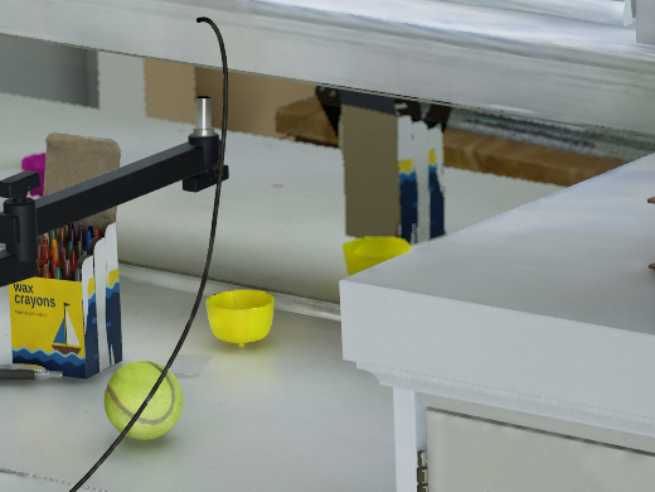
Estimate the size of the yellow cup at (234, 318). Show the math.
Physical size: about 5.4 cm
Edges: (207, 318), (272, 318)
Apparent size = 272 - 207 = 65 px
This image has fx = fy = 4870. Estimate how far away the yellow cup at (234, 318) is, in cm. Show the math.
Depth = focal length * physical size / apparent size = 4870 * 5.4 / 65 = 404.6 cm
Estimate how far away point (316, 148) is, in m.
4.135
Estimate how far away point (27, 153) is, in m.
4.355
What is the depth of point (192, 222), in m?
4.249
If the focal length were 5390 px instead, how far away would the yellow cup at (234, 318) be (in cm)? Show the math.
Depth = focal length * physical size / apparent size = 5390 * 5.4 / 65 = 447.8 cm
